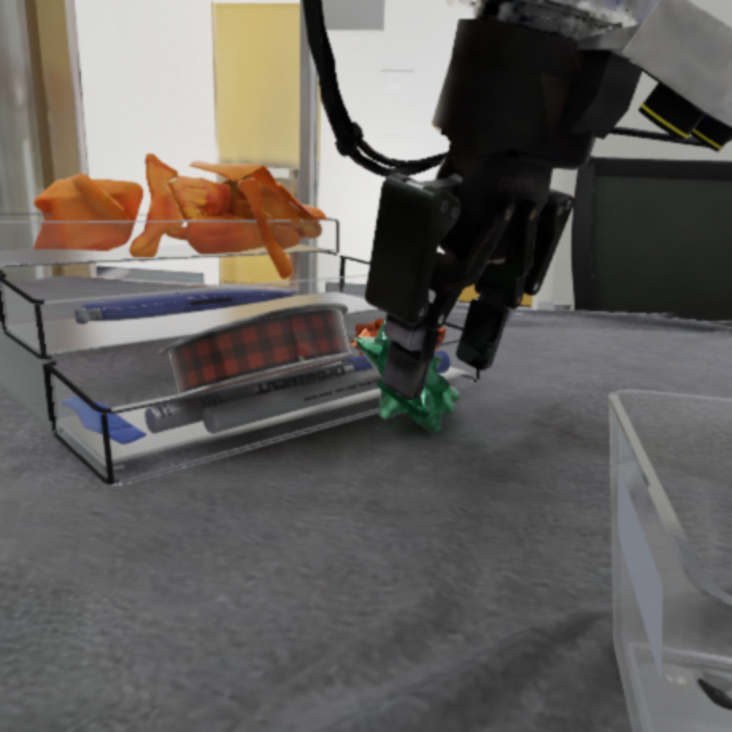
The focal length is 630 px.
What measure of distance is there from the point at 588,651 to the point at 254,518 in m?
0.132

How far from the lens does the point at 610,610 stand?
0.195 meters

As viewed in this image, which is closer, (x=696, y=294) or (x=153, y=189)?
(x=153, y=189)

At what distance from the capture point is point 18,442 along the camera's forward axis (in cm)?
31.6

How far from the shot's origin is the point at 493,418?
37.0cm

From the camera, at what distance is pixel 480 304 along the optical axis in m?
0.353

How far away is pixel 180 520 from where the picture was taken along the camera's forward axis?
0.820 feet

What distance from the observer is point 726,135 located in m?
0.257

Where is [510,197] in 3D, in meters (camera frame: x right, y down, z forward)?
(0.066, -0.076, 0.282)

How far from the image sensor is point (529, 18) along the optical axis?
0.799ft

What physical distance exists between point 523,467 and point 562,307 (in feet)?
3.562

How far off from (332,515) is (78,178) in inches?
12.43

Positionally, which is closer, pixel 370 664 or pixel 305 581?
pixel 370 664

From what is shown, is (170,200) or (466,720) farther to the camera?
(170,200)

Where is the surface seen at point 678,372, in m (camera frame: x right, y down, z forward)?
(0.244, 0.005, 0.480)

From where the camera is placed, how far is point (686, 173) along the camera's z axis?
1.256m

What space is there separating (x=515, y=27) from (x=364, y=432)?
205 mm
